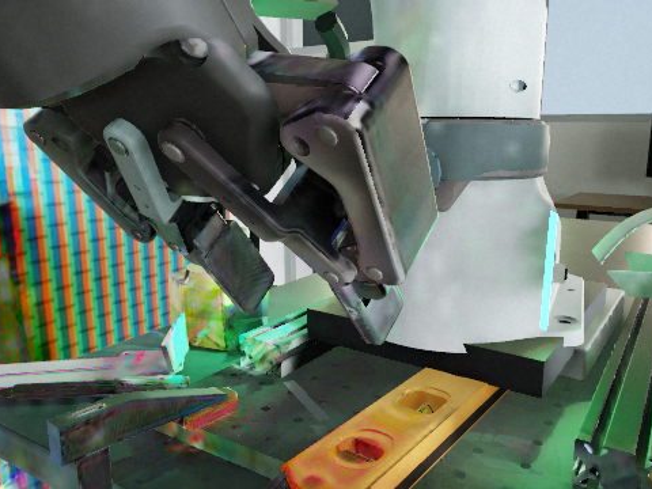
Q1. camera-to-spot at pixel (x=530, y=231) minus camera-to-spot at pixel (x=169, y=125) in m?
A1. by 0.18 m

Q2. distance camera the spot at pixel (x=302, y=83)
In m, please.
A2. 0.12 m, roughly.

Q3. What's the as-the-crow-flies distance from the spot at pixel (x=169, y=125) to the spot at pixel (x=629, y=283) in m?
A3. Around 0.23 m, point to point.

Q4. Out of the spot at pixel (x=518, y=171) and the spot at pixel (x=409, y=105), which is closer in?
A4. Pretty sure it's the spot at pixel (x=409, y=105).

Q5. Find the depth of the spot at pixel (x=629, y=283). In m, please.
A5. 0.26 m, roughly.

